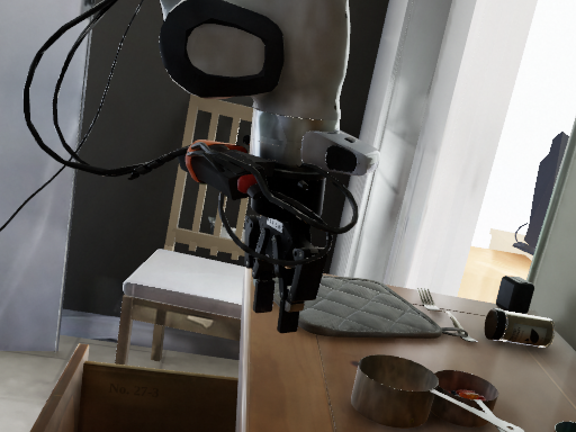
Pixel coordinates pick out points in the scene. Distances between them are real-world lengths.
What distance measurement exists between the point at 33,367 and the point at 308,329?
1.89m

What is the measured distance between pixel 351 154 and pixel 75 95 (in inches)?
74.46

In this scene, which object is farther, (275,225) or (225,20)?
(275,225)

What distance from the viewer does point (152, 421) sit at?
1054 millimetres

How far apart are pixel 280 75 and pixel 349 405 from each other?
0.33 metres

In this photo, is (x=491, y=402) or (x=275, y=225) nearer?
(x=491, y=402)

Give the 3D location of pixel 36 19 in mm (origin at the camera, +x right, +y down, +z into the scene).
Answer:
(-717, -559, 2372)

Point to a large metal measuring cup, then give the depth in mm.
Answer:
(387, 377), 783 mm

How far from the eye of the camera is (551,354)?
1.00 meters

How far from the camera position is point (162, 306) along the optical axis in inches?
88.36

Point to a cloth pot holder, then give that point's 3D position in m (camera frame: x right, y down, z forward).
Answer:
(347, 308), at (0.079, 0.124, 0.996)

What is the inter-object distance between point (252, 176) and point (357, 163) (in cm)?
11.1

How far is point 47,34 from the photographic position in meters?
2.39

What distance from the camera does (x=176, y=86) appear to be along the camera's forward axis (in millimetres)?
2665

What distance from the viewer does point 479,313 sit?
1.13 metres

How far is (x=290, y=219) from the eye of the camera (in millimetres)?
768

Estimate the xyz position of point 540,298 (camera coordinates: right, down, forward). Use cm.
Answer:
(44.3, 14.3, 126.7)

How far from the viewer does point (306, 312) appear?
95.5 cm

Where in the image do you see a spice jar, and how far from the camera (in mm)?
(538, 325), 1003 mm
